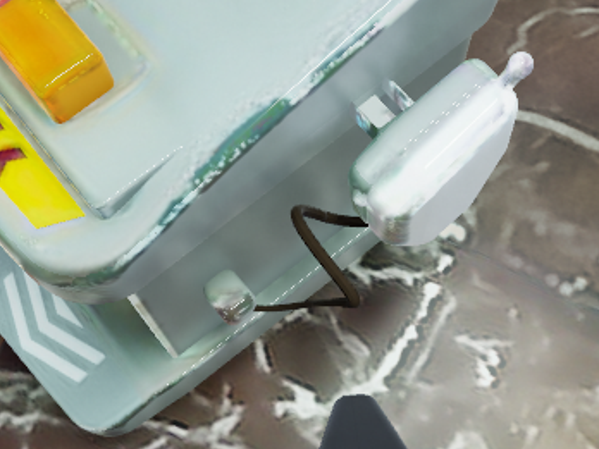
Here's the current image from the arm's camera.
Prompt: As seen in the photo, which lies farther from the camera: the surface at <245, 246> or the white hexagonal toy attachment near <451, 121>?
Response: When the surface at <245, 246> and the white hexagonal toy attachment near <451, 121> are compared by camera distance, the farther is the surface at <245, 246>.

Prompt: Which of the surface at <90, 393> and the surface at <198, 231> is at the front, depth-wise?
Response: Comparing the surface at <90, 393> and the surface at <198, 231>, the smaller distance from the camera belongs to the surface at <198, 231>.

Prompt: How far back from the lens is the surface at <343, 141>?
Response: The estimated depth of the surface at <343, 141> from the camera is 25.6cm.

